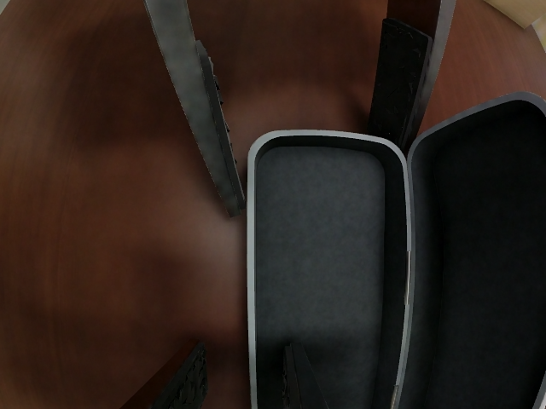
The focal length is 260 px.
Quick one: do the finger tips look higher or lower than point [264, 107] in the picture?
Lower
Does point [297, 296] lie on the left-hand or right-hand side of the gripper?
Right
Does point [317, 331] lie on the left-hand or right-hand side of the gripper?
Right
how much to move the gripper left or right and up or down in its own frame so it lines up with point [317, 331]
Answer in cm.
Right 2.8 cm, up 1.2 cm
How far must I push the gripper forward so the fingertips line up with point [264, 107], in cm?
Roughly 1.1 cm
